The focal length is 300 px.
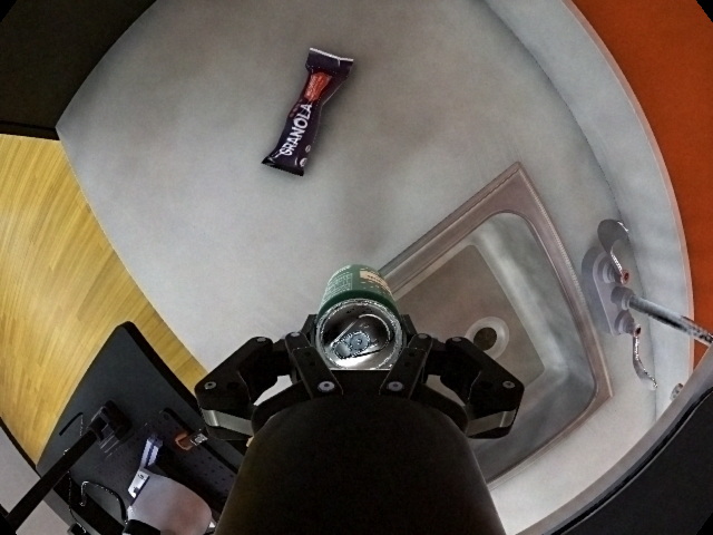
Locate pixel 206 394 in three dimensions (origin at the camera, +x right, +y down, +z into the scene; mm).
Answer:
(-60, 51, 101)

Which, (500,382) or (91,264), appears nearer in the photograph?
(500,382)

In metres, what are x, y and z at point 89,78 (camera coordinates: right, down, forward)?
(-0.416, -0.294, 0.261)

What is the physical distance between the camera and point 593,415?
0.381 metres

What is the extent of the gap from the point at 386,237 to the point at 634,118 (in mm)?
325

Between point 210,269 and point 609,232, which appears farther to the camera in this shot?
point 210,269

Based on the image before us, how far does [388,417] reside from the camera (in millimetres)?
64

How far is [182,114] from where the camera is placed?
285 millimetres

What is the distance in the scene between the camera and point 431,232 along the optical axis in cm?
31.5

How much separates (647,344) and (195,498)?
0.876 metres

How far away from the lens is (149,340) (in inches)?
50.17

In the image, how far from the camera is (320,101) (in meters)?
0.265

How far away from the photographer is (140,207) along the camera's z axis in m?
0.307

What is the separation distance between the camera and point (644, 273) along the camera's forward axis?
12.36 inches

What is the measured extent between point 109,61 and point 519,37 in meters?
0.579

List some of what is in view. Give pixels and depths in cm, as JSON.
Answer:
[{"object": "faucet handle", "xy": [609, 230], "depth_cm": 23.1}, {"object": "faucet spout", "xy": [648, 308], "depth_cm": 23.8}, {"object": "purple snack bar", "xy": [333, 68], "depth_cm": 26.3}]

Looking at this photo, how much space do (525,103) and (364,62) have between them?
199 millimetres

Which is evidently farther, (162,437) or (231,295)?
(162,437)
